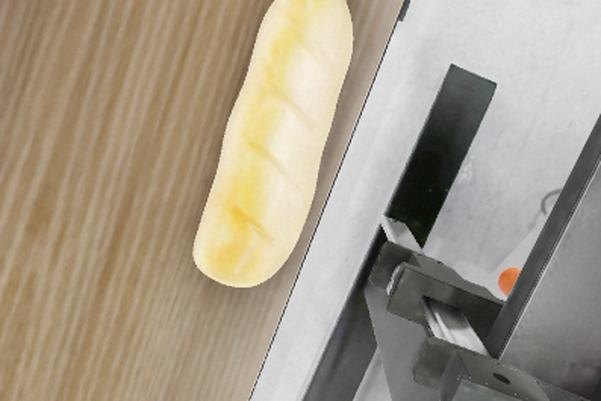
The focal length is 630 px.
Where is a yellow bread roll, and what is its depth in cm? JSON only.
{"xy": [277, 167], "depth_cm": 18.7}
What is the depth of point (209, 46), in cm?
20.4
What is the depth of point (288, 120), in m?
0.185
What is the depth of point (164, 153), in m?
0.212
